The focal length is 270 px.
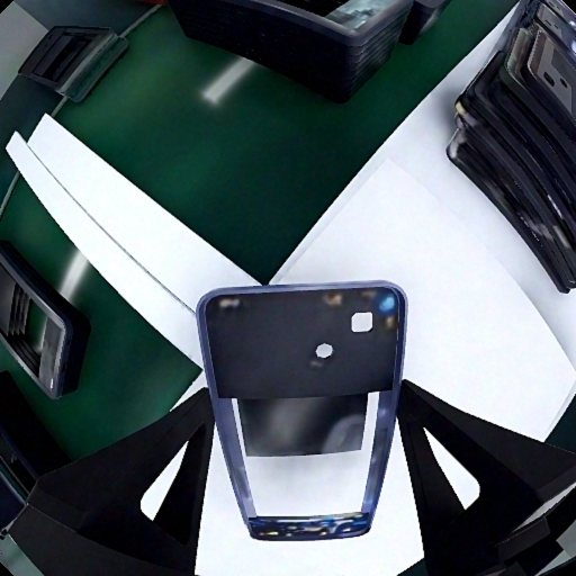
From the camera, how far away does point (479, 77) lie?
0.098m

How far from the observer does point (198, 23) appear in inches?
5.08

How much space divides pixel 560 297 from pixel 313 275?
0.723 feet

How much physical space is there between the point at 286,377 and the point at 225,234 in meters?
0.100

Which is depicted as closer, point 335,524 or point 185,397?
point 335,524

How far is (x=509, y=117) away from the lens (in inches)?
3.81

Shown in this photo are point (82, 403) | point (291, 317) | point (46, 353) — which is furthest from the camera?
point (82, 403)

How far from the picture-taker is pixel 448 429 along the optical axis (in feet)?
0.199

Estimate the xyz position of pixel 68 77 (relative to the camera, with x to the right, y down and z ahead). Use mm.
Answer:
(-203, -195, 139)

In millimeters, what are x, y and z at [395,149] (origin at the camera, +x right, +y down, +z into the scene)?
(70, -90, 153)

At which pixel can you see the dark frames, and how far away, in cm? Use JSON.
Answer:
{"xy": [57, 87], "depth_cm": 14.0}

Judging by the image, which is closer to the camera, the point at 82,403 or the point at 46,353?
the point at 46,353

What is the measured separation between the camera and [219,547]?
180 mm

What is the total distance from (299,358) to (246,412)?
3.6 cm

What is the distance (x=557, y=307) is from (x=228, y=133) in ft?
0.969

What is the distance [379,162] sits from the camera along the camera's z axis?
15.4 centimetres

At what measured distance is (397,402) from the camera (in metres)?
0.099

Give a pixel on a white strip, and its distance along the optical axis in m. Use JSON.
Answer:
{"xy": [116, 264], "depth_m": 0.161}

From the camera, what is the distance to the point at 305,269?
0.517 feet
